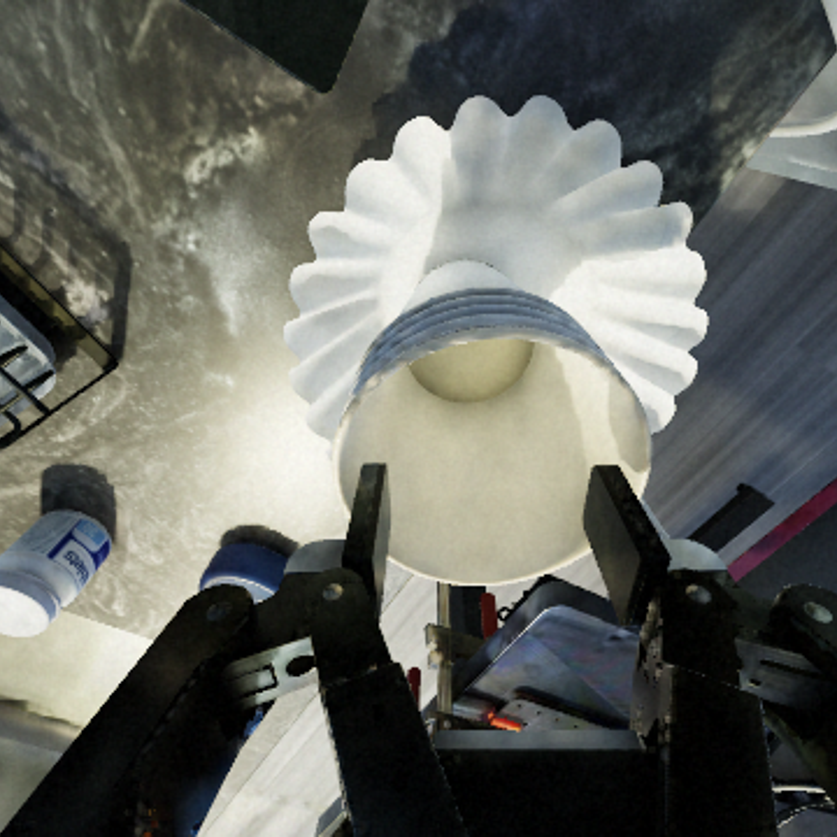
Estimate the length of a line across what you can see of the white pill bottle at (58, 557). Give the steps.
Physical span: about 4.9 cm
Opposite edges: (25, 531), (88, 581)
Apparent span = sqrt((88 - 25)^2 + (581 - 531)^2) = 80 px
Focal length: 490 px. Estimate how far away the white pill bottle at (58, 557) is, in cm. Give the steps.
Depth = focal length * physical span / apparent span = 490 * 4.9 / 80 = 30.0 cm
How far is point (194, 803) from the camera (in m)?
0.078
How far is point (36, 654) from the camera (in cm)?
64.3
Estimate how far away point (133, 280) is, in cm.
25.7
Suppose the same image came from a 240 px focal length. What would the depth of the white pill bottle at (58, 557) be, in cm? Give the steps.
Depth = focal length * physical span / apparent span = 240 * 4.9 / 80 = 14.7 cm
